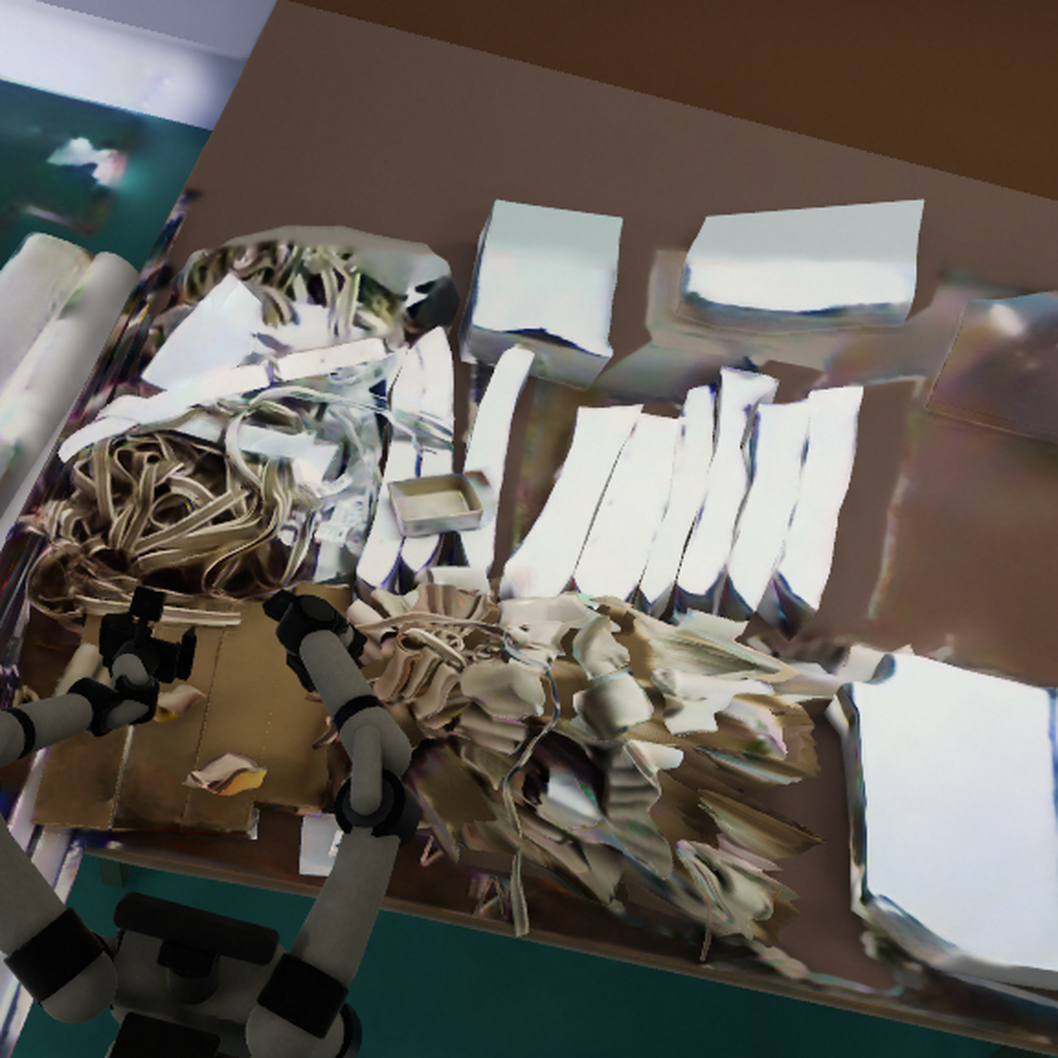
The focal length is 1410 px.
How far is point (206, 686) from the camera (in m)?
2.23
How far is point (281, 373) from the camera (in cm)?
243.0
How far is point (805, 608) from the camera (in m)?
2.46
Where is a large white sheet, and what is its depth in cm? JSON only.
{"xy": [939, 860], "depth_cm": 220.4}
